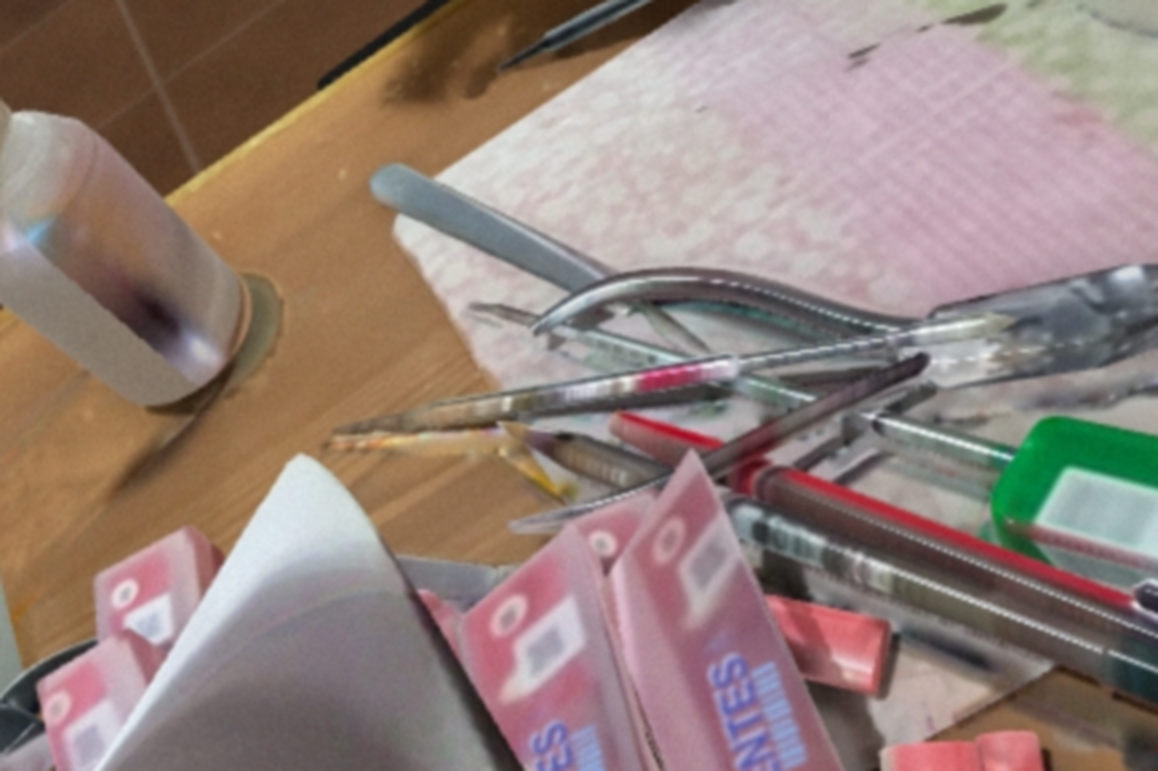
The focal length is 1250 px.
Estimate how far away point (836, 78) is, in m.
0.323
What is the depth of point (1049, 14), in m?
0.304
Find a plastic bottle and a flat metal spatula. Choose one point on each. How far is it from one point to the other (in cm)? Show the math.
Plastic bottle: at (41, 236), depth ≈ 30.6 cm
Flat metal spatula: at (561, 262), depth ≈ 32.5 cm
Difference in the image plane ≈ 13.0 cm
Depth difference = 32.5 − 30.6 = 1.9 cm
Straight-line distance = √(difference in the image plane² + depth difference²) = √(13.0² + 1.9²) = 13.1 cm
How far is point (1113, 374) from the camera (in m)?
0.246
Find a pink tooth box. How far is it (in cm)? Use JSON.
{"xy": [737, 748], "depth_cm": 19.6}
